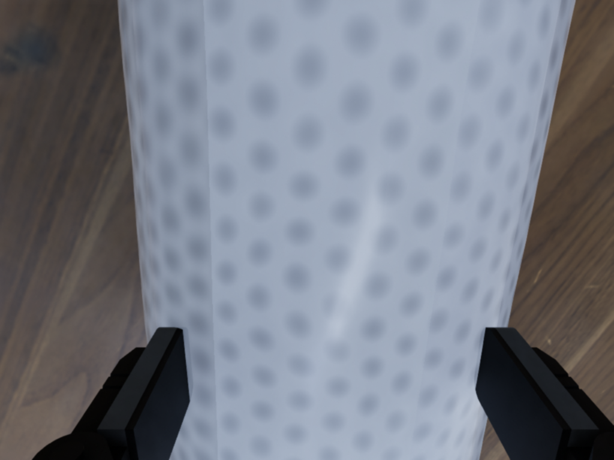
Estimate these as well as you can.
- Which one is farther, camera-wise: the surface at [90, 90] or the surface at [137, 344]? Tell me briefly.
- The surface at [137, 344] is further away.
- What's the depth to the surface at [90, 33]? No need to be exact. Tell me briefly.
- Roughly 0.18 m from the viewpoint.
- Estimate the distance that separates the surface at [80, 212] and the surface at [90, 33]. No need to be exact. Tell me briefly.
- ~0.08 m
